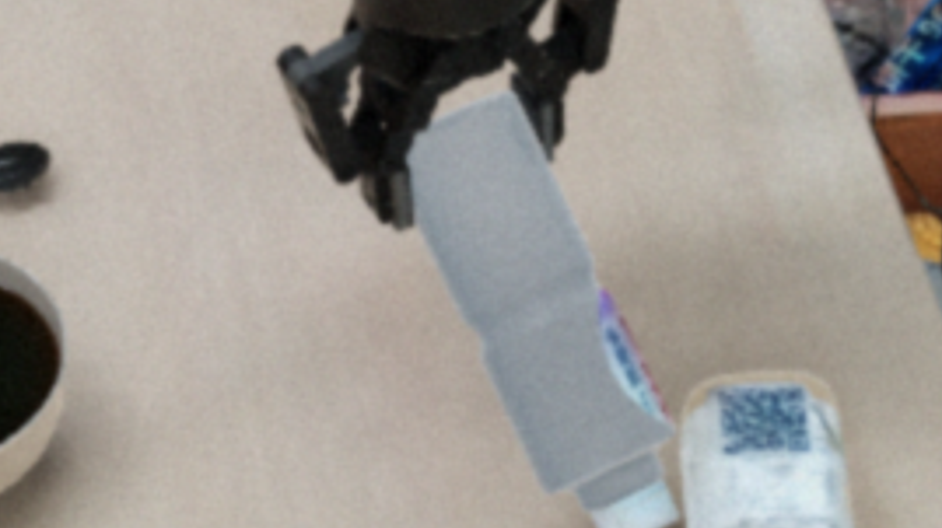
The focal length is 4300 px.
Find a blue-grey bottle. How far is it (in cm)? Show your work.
Location: (523, 326)
Edges: (444, 115), (626, 496)
Span in the image = √((626 - 444)² + (496 - 115)²) = 422 px
True span ≈ 16.2 cm
Depth = focal length · true span / span in the image = 4300 · 16.2 / 422 = 165.1 cm
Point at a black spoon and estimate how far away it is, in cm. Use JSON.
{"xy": [5, 162], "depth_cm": 181.7}
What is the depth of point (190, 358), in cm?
175.4
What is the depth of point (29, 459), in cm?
168.0
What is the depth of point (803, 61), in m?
1.856
